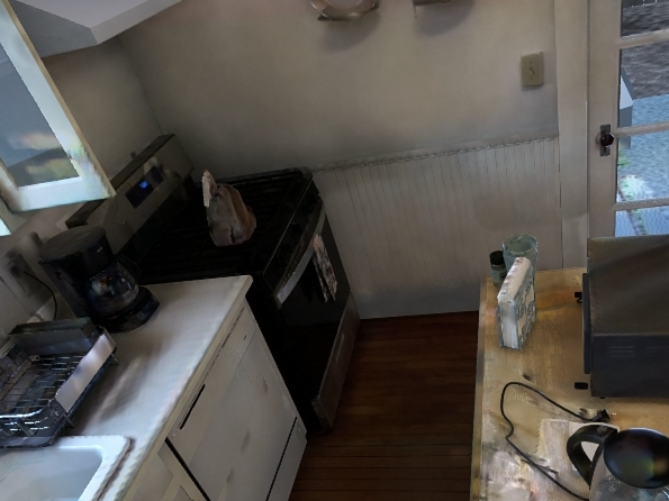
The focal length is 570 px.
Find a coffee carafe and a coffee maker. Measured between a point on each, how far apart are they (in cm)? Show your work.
Coffee carafe: at (106, 297), depth: about 184.1 cm
Coffee maker: at (64, 249), depth: about 174.7 cm
Difference in the image plane: about 16.1 cm
Depth difference = 184.1 - 174.7 = 9.4 cm
Straight-line distance = sqrt(difference in the image plane^2 + depth difference^2) = sqrt(16.1^2 + 9.4^2) = 18.6 cm
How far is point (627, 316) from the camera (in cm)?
115.3
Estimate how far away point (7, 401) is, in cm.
163.7
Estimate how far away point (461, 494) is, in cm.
220.5
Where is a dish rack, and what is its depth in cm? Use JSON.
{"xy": [73, 374], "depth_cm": 157.1}
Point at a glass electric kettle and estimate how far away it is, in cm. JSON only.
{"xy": [641, 475], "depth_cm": 86.8}
